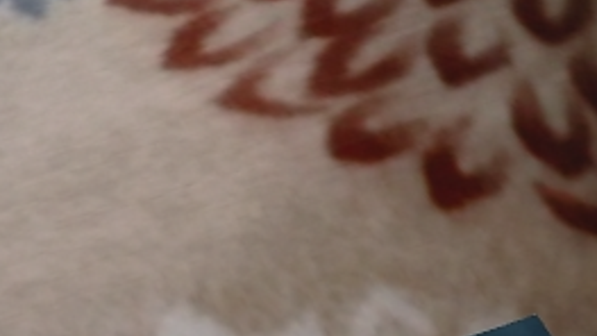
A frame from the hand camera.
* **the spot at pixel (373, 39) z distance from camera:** 90.2 cm
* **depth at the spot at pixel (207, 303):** 76.3 cm
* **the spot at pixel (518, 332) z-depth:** 33.1 cm
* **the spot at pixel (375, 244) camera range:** 79.3 cm
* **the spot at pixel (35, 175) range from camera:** 81.8 cm
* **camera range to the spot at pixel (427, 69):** 88.6 cm
